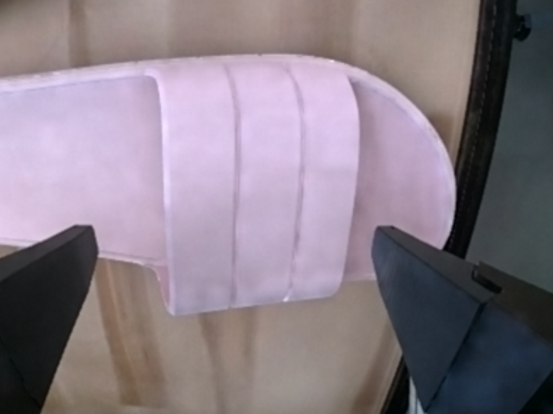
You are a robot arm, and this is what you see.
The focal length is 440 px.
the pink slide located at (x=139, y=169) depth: 17.3 cm
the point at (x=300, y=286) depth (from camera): 16.9 cm
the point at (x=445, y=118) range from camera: 19.8 cm
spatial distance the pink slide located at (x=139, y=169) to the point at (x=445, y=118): 14.2 cm
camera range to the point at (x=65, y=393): 26.7 cm
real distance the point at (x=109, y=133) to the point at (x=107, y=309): 11.6 cm
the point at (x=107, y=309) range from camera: 23.4 cm
